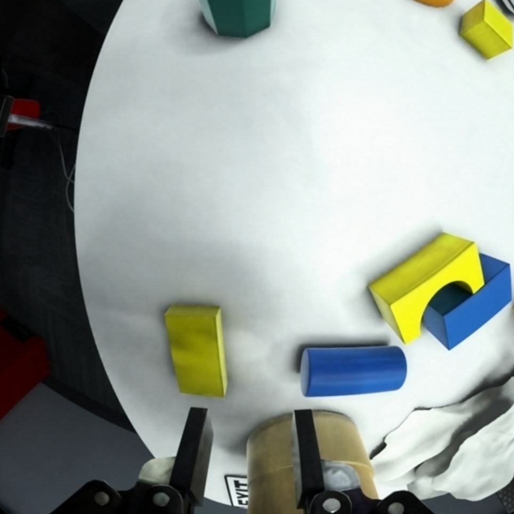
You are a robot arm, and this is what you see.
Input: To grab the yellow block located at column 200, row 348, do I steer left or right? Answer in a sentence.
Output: To line up with the yellow block located at column 200, row 348, the gripper must shift left.
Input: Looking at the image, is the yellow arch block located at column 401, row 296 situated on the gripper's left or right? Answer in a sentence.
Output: To center on the yellow arch block located at column 401, row 296, the arm must translate right.
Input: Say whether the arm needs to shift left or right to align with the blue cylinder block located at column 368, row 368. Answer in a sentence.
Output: With respect to the fingers, the blue cylinder block located at column 368, row 368 is located on the right.
